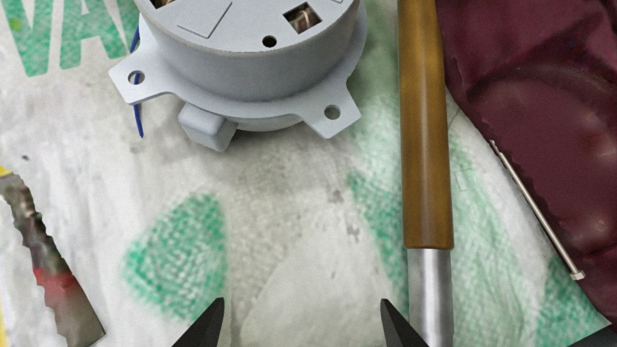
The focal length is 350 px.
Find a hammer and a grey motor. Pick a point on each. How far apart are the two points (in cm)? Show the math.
Hammer: at (424, 105), depth ≈ 19.4 cm
Grey motor: at (217, 0), depth ≈ 13.8 cm
Offset across the image ≈ 10.6 cm
Depth offset = 19.4 - 13.8 = 5.6 cm
Straight-line distance = √(offset across the image² + depth offset²) = √(10.6² + 5.6²) = 12.0 cm
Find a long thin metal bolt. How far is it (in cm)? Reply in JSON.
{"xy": [580, 274], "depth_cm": 19.0}
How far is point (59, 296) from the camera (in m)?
0.167
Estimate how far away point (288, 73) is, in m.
0.150
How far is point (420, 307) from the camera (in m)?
0.167
